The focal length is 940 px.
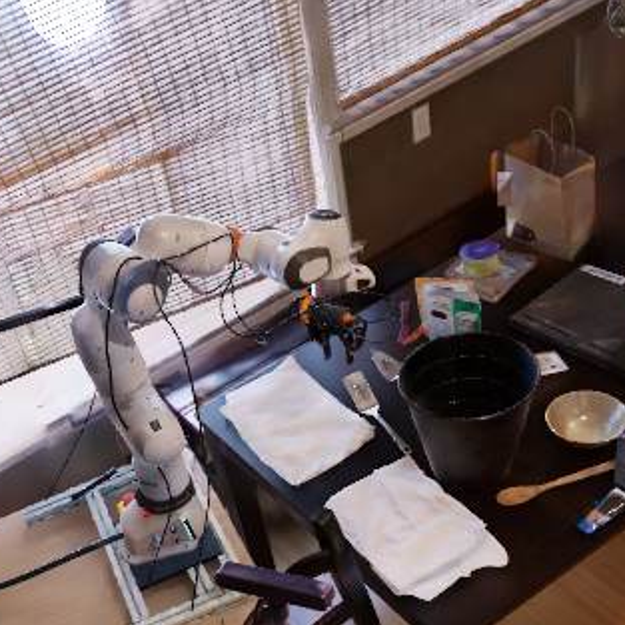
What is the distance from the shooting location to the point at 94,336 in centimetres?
168.4

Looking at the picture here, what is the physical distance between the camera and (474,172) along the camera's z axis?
360.8 cm

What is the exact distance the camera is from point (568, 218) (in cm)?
263.5

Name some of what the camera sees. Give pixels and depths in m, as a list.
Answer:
- brown paper bag [540, 176]: 2.623 m
- bowl [580, 428]: 2.213 m
- white towel [314, 436]: 2.293 m
- black bin [452, 410]: 2.193 m

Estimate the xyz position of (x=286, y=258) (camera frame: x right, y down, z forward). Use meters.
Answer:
(-0.058, -0.100, 1.907)

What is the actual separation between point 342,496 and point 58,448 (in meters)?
1.20

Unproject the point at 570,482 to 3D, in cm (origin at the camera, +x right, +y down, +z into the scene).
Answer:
(54.0, 37.1, 208.8)

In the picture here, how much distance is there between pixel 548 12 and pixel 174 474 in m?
2.23

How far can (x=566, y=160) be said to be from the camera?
2704 millimetres

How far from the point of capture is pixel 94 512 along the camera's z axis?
7.078 feet

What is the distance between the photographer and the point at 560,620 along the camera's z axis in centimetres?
267.6

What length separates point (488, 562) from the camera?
1901 mm

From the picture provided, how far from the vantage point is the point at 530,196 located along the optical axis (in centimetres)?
270.0
